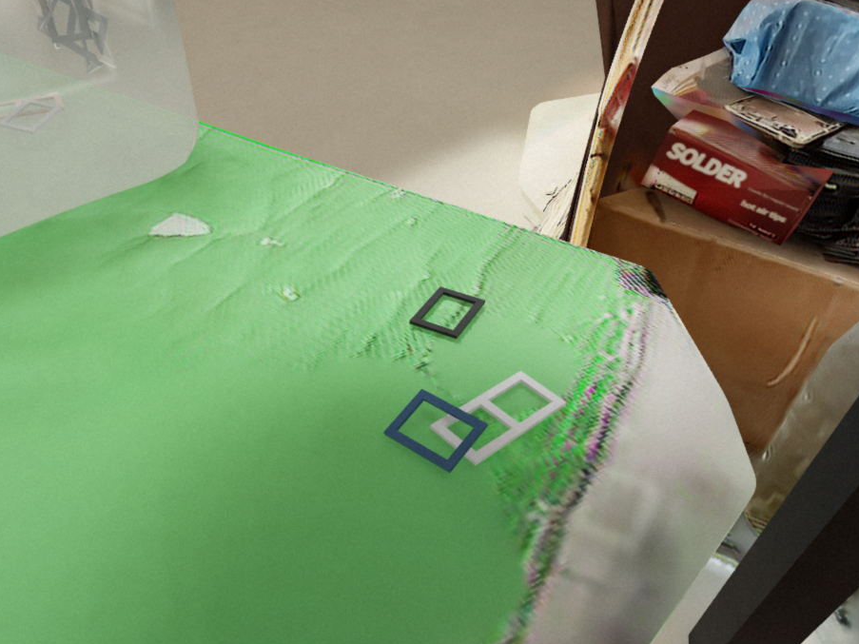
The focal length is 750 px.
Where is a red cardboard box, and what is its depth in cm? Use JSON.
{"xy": [730, 190], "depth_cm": 62.0}
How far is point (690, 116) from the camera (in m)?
0.65
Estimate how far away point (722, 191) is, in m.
0.62
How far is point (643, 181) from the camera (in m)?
0.67
